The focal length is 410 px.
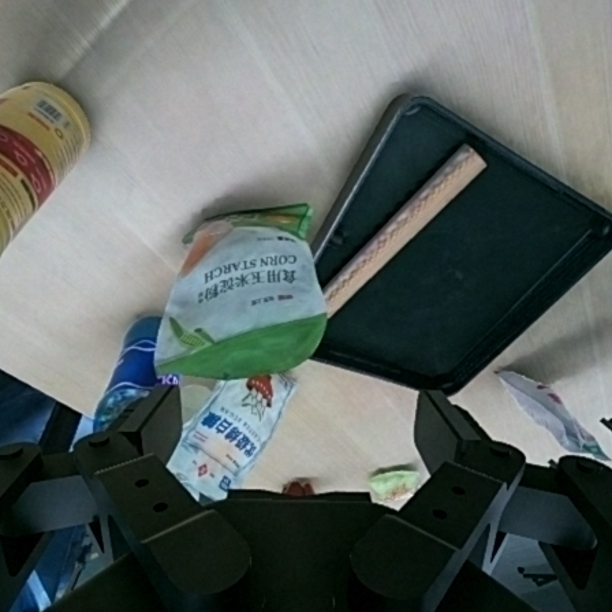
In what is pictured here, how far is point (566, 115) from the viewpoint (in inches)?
15.45

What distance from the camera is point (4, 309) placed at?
44.2 cm

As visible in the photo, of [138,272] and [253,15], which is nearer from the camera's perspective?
[253,15]

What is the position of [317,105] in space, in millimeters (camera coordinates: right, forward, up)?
(9, 364, 162)

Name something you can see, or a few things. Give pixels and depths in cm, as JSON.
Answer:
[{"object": "green snack bag", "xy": [384, 482], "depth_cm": 71.6}, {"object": "wooden rolling pin", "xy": [369, 257], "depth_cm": 42.0}]

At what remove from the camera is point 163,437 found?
12.4cm

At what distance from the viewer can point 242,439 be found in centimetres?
46.4

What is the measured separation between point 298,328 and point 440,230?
0.231 metres

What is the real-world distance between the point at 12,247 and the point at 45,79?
0.530 feet

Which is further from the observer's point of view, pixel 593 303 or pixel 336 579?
pixel 593 303

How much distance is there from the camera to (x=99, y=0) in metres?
0.309

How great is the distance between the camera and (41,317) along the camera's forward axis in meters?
0.453

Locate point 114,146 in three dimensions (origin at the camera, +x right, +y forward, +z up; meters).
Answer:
(-0.163, 0.363, 0.131)

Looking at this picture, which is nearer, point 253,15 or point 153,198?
point 253,15

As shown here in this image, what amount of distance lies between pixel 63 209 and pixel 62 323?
0.140 metres

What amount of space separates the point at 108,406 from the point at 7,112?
0.741ft

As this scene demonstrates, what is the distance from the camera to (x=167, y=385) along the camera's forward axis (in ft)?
0.450

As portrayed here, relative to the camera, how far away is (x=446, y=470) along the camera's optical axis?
0.273ft
